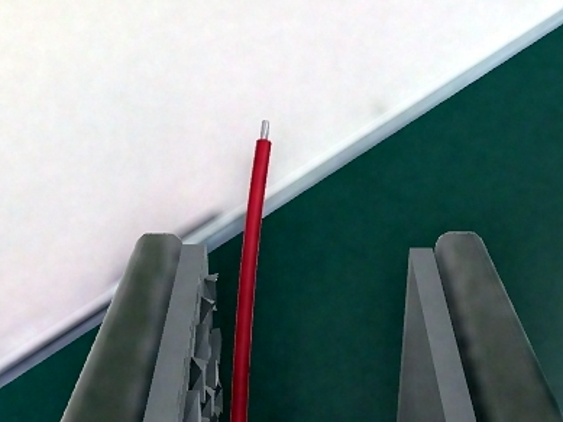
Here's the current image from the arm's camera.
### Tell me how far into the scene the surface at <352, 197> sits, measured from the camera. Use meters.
0.111m.

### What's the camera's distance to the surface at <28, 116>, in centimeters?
10.8cm.

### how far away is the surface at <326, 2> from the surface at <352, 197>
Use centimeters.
2.6cm.

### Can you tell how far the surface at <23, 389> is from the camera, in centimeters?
10.2cm.

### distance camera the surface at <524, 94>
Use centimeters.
11.6cm.

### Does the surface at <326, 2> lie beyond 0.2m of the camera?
No.

